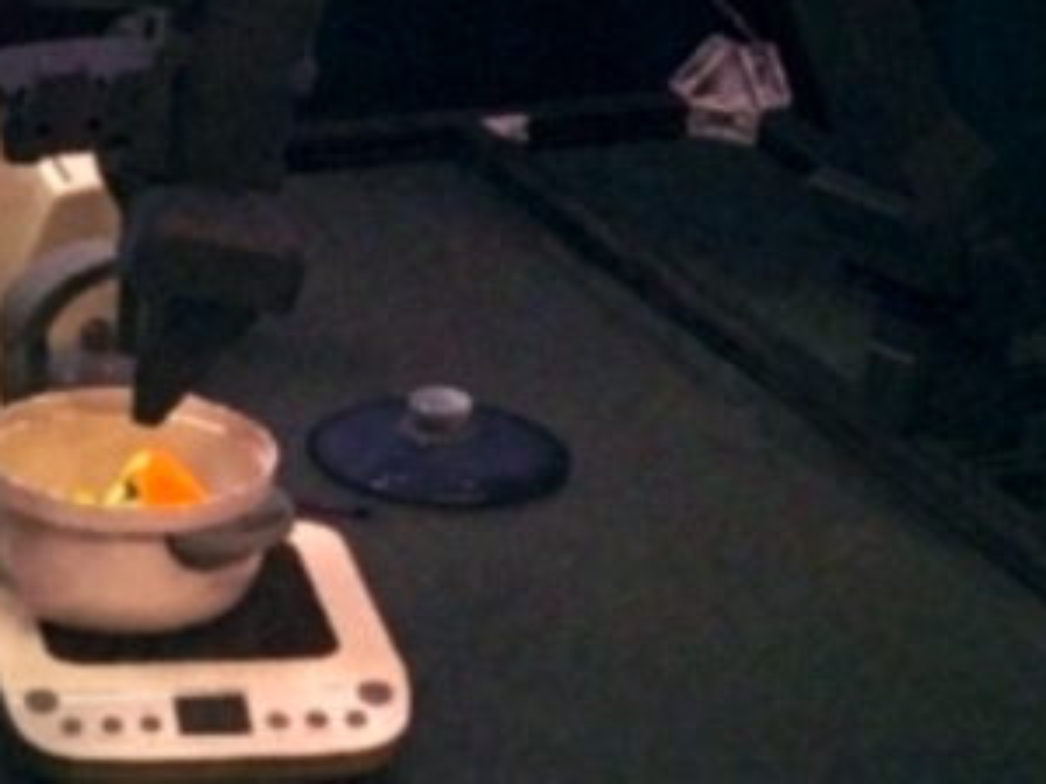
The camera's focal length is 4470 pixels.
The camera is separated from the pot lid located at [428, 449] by 1.94 meters.
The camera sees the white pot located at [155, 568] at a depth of 1.68 meters.
